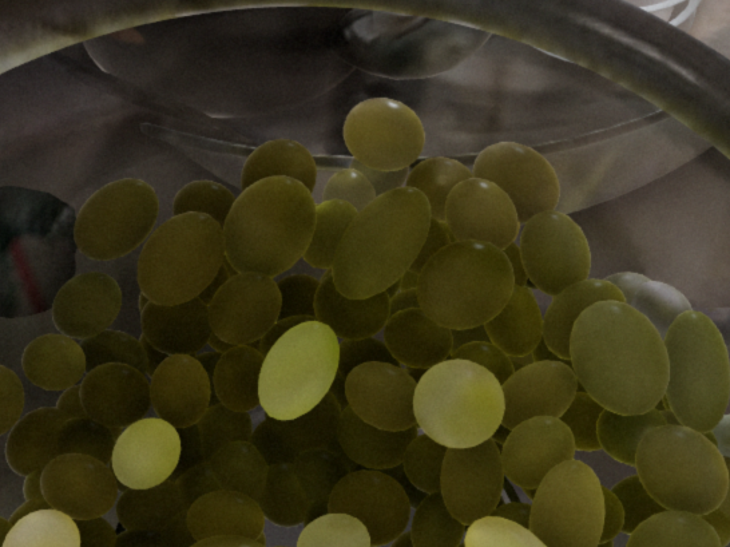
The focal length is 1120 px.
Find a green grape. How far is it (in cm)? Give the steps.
Position in the image: (135, 455)
Edge pixels: (146, 418), (146, 489)
Span in the image = 489 - 418 = 71 px
Actual span: about 1.7 cm
Distance from the camera = focal length * actual span / span in the image = 1120 * 1.7 / 71 = 26.8 cm
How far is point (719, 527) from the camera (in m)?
0.255
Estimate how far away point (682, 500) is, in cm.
23.0
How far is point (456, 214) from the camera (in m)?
0.261
